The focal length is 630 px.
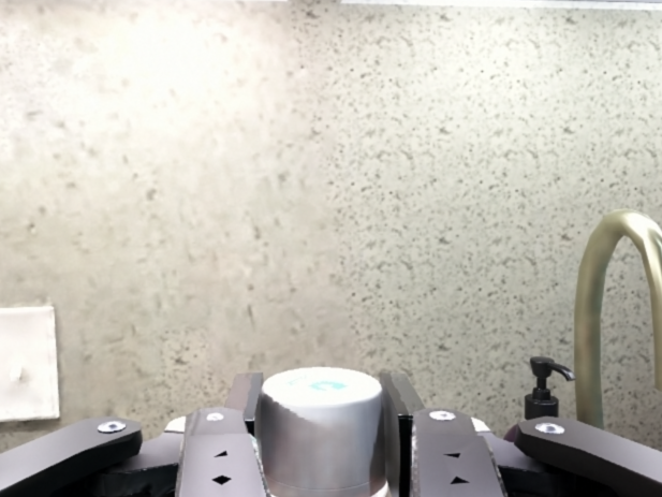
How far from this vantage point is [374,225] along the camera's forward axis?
2.258ft

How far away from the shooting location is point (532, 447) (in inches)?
4.51

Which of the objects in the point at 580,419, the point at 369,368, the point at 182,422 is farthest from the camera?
the point at 369,368

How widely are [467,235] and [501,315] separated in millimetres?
100

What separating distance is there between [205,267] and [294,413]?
530 millimetres

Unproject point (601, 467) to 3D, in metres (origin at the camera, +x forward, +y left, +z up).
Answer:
(0.104, -0.043, -0.035)

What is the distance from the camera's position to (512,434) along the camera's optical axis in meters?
0.63

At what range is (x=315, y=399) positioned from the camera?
0.476 ft

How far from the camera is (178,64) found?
0.63 metres

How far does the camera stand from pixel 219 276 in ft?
2.17

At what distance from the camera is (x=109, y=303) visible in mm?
644

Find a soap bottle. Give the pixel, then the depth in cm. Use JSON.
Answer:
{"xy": [539, 398], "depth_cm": 62.1}

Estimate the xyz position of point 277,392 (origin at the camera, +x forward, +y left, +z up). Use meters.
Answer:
(0.150, 0.013, -0.034)

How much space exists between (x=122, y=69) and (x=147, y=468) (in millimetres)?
584

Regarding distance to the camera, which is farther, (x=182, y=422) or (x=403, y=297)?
(x=403, y=297)

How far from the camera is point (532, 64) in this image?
70.2 cm

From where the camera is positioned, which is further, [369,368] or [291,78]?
[369,368]
